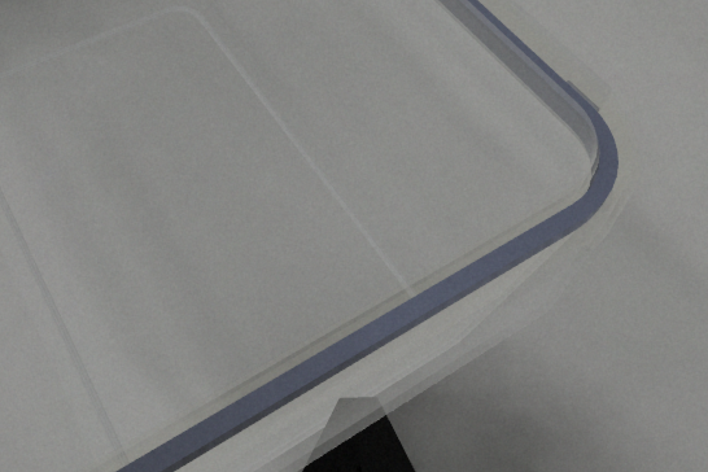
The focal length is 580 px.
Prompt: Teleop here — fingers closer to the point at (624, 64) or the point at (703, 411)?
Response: Closer one's the point at (703, 411).

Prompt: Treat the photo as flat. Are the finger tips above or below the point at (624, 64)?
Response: The finger tips appear below the point at (624, 64) in the photo.

